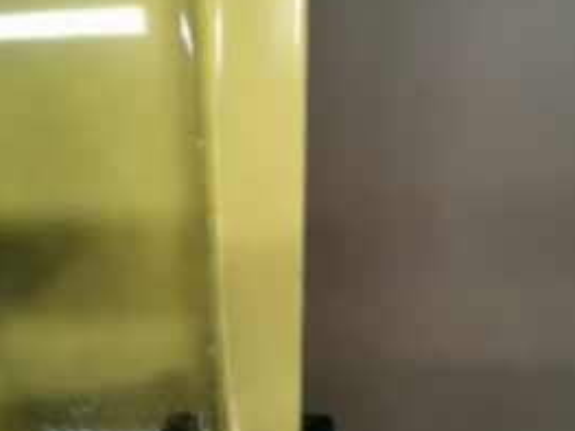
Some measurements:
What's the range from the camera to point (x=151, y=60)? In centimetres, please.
8.2 centimetres

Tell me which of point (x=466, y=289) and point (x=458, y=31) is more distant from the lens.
Point (x=466, y=289)

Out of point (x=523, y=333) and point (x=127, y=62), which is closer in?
Point (x=127, y=62)

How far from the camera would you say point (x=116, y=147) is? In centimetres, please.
9.0 centimetres

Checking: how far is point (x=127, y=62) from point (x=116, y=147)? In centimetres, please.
2.0 centimetres

